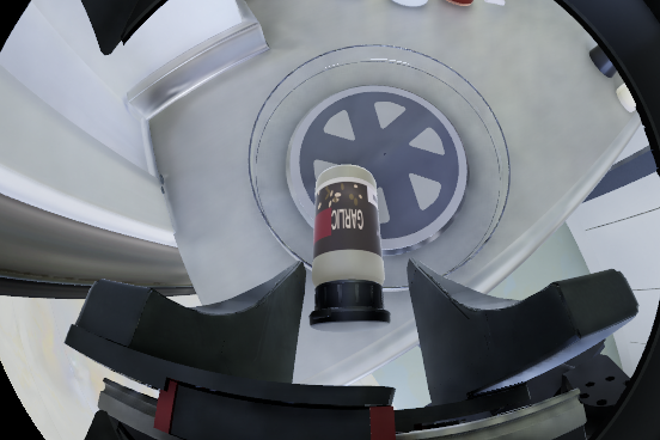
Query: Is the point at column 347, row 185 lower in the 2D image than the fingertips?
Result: nope
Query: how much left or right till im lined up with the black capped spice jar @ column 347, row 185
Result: 0.4 cm to the left
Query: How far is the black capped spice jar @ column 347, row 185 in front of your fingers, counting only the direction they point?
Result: 3.9 cm
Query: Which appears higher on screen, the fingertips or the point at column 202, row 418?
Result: the fingertips
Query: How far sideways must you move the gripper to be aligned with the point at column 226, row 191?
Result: 11.2 cm to the left
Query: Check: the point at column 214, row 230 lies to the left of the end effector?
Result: yep
